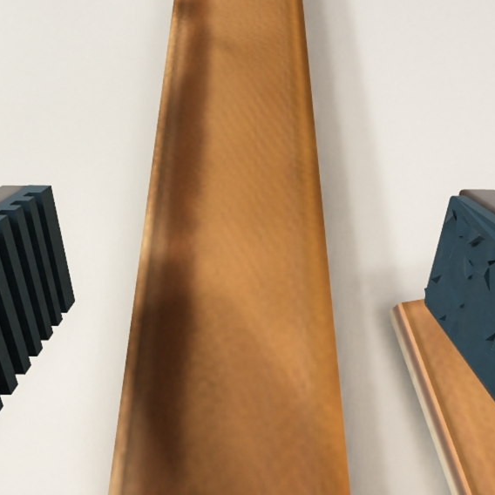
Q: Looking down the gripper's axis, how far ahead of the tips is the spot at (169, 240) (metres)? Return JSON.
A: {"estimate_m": 0.022}
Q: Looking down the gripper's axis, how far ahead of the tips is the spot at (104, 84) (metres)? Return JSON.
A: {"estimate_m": 0.106}
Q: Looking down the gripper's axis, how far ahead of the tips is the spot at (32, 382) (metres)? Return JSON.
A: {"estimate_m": 0.015}
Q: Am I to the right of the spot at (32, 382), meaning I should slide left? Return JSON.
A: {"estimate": true}
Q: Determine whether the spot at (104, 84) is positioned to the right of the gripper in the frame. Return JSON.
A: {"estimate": false}
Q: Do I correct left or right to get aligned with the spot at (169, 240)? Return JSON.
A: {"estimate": "left"}
